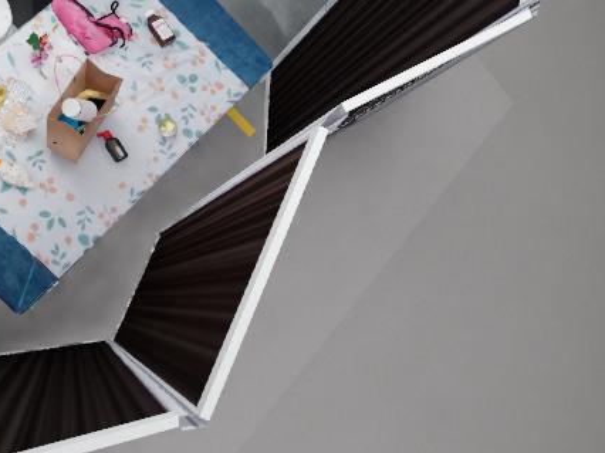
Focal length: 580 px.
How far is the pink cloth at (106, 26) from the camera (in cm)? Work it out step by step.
Real size ≈ 20.6 cm
Opposite edges: (64, 26), (130, 26)
Apparent size = 130 − 64 = 66 px
Distance = focal length × real size / apparent size = 580 × 20.6 / 66 = 181.0 cm
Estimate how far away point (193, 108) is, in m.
1.948
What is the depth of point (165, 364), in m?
1.269
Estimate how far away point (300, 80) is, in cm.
235.3
